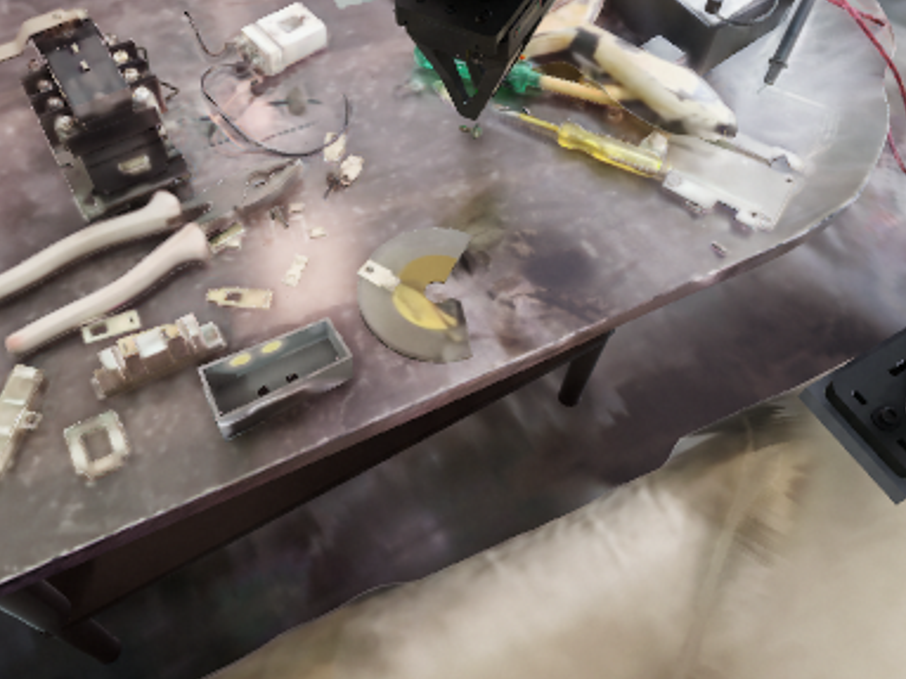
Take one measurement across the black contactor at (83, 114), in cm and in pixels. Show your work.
Actual size ≈ 7.8 cm
Edges: (47, 140), (148, 68)
Apparent size = √((148 - 47)² + (140 - 68)²) = 124 px
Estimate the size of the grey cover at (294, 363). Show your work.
Actual size ≈ 8.3 cm
Edges: (210, 406), (342, 340)
Apparent size = √((342 - 210)² + (406 - 340)²) = 148 px
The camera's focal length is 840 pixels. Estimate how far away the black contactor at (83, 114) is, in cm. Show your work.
Distance = focal length × actual size / apparent size = 840 × 7.8 / 124 = 52.8 cm
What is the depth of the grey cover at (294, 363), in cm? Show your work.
Distance = focal length × actual size / apparent size = 840 × 8.3 / 148 = 47.1 cm
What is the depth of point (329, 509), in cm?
100.4
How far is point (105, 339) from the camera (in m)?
0.511
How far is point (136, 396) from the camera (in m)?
0.493
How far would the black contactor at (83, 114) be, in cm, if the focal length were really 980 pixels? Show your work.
Distance = focal length × actual size / apparent size = 980 × 7.8 / 124 = 61.6 cm
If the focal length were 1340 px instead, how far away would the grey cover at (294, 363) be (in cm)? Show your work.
Distance = focal length × actual size / apparent size = 1340 × 8.3 / 148 = 75.1 cm
